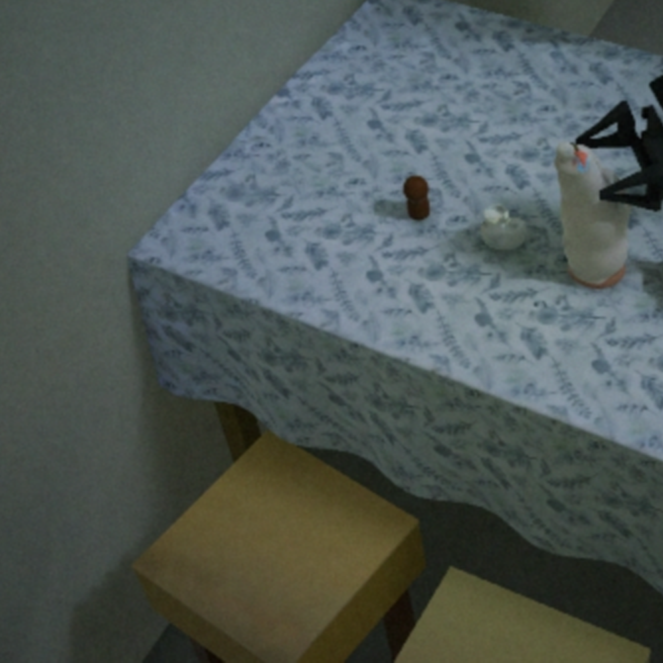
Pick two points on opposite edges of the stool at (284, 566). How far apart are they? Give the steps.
True size ≈ 31.3 cm
Opposite edges: (207, 489), (360, 642)
Size in pixels = sqrt((360 - 207)^2 + (642 - 489)^2) = 216 px
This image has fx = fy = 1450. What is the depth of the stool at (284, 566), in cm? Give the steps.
Depth = focal length * true size / size in pixels = 1450 * 31.3 / 216 = 210.1 cm
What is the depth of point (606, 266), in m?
1.858
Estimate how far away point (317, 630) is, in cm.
194.5
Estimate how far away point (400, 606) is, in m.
2.182
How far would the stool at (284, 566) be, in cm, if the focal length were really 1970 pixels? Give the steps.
Depth = focal length * true size / size in pixels = 1970 * 31.3 / 216 = 285.5 cm
